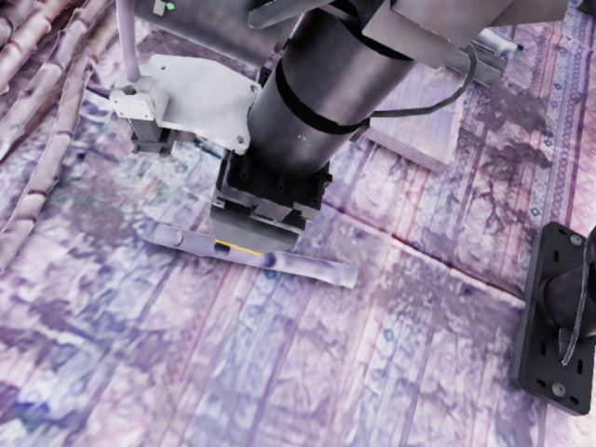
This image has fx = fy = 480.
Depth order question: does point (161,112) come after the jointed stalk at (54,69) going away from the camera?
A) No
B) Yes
A

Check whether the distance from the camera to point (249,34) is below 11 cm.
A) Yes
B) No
B

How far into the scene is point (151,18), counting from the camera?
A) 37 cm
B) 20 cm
B

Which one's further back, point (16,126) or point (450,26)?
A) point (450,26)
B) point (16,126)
B

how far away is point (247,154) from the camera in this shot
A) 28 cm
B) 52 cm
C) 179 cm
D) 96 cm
A

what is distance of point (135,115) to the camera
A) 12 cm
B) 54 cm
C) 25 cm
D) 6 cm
C

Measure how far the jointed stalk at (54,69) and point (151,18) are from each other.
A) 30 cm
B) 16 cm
A

